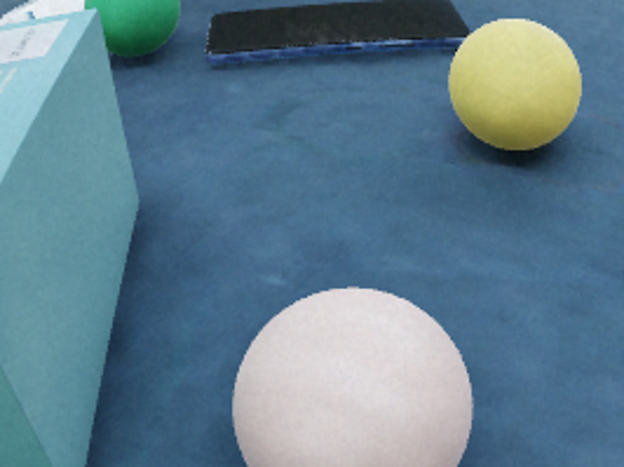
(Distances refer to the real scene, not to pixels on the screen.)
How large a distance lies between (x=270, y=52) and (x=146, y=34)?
78mm

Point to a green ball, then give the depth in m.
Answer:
[123, 5], 0.437 m

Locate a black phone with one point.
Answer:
(327, 29)

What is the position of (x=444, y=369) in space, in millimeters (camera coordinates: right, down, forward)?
(32, 32, 176)

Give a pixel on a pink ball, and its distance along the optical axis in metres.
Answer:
(388, 418), 0.165 metres

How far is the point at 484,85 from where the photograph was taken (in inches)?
12.66

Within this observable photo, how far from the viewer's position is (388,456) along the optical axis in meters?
0.165

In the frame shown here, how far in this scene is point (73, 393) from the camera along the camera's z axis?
218mm

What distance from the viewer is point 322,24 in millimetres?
473

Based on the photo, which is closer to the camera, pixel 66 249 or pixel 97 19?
pixel 66 249

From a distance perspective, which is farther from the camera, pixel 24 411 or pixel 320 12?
pixel 320 12

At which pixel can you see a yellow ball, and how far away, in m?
(531, 106), 0.317 m

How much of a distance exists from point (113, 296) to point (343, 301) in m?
0.124

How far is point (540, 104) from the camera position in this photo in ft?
1.040

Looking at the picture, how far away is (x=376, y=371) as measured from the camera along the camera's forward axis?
0.551 feet

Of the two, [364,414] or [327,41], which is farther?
[327,41]

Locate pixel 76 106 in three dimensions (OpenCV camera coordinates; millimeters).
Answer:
(-79, -44, 245)

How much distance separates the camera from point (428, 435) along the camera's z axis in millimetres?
168

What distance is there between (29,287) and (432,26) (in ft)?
1.121

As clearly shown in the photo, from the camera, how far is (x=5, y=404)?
0.176 m

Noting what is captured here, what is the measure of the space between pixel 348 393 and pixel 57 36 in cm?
17.4
